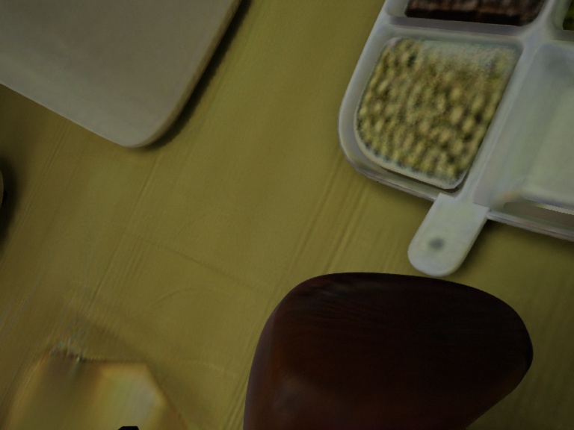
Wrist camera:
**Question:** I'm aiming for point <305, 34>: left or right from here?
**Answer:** Right.

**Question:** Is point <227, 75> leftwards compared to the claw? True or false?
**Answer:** True.

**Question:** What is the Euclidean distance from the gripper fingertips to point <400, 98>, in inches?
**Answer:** 7.6 inches.

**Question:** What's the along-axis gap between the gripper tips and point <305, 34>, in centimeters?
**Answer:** 27.4 centimeters.

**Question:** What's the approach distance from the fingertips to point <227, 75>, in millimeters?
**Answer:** 295 millimeters.

